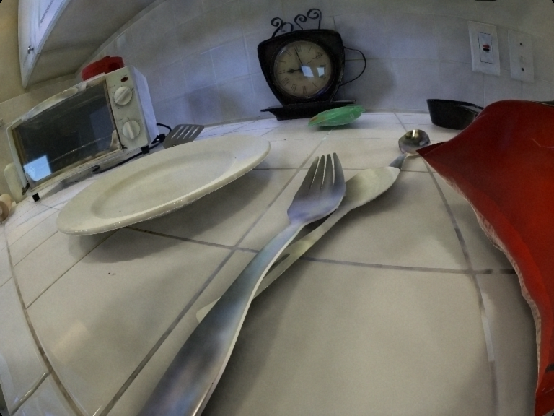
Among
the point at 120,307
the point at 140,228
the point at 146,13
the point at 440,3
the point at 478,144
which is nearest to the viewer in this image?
the point at 478,144

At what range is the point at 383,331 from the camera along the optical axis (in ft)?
0.207

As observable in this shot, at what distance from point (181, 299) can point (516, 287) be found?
14.1 centimetres

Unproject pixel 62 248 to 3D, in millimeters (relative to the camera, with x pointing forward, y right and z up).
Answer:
(144, -185, -35)

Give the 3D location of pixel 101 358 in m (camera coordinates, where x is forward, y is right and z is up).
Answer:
(0.061, -0.068, -0.058)

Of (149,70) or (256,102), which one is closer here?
(256,102)

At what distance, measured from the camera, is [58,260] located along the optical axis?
127 mm

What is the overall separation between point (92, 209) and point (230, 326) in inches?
7.43

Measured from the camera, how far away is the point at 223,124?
0.628 metres

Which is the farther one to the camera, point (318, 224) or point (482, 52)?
point (482, 52)

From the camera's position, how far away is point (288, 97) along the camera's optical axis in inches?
18.81

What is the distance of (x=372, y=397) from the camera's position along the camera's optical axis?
1.78 inches

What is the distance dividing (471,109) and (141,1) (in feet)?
2.887

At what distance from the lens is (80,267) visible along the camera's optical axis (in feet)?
0.383

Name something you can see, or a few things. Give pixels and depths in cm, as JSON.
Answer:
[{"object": "white plate", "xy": [161, 180], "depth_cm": 21.7}, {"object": "green packet", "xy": [336, 114], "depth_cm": 32.9}, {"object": "white toaster oven", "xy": [69, 122], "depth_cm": 34.6}, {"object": "black kitchen utensil", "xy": [456, 116], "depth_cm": 25.8}, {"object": "black clock", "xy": [305, 56], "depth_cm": 40.7}, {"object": "metal fork", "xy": [187, 377], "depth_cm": 5.0}]

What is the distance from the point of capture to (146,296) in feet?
0.301

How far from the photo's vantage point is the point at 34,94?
0.602 m
